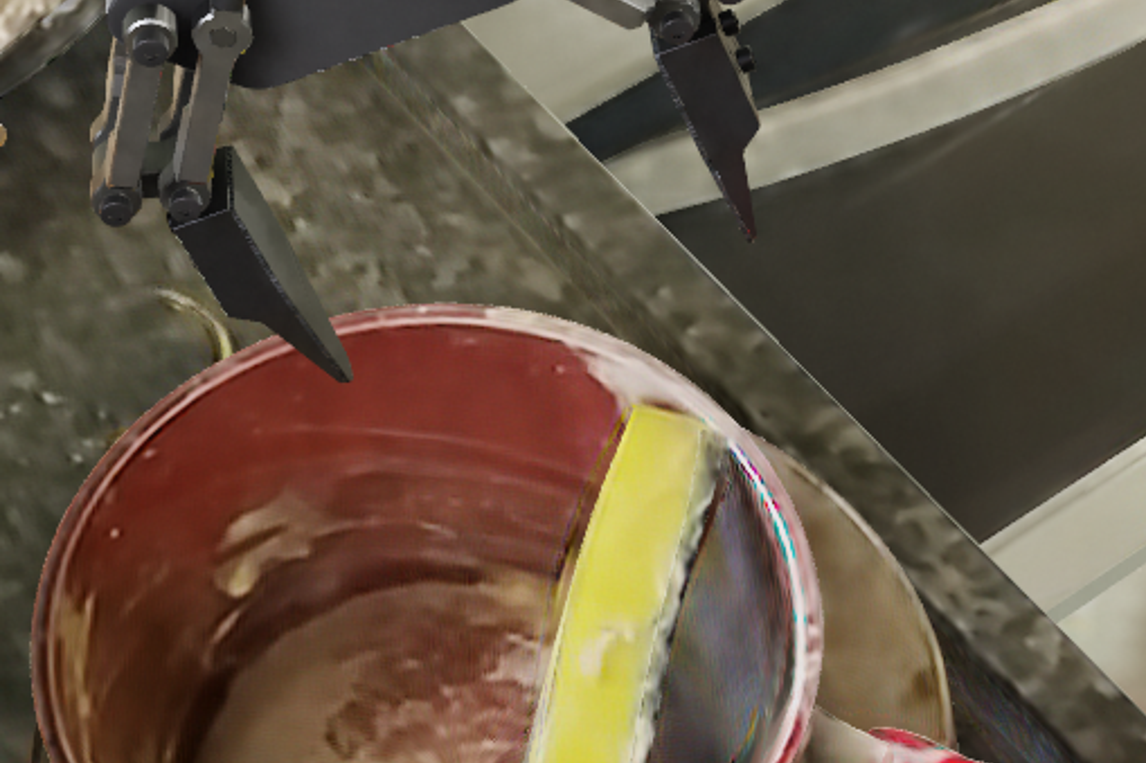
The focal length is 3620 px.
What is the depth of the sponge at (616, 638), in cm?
85.7
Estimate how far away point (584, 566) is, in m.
0.806
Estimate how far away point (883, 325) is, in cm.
143.5
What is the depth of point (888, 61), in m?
1.309
